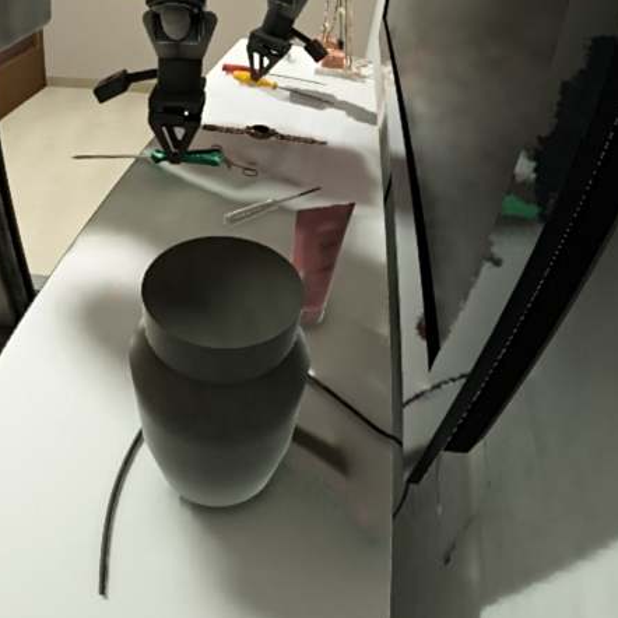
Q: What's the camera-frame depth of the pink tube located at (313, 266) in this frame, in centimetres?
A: about 43.1 centimeters
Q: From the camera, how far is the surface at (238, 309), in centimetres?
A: about 23.5 centimeters
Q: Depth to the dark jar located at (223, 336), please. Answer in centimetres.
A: about 22.2 centimeters
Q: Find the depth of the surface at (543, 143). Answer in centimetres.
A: about 14.8 centimeters
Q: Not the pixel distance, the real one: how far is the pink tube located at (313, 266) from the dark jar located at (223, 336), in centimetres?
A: about 21.9 centimeters
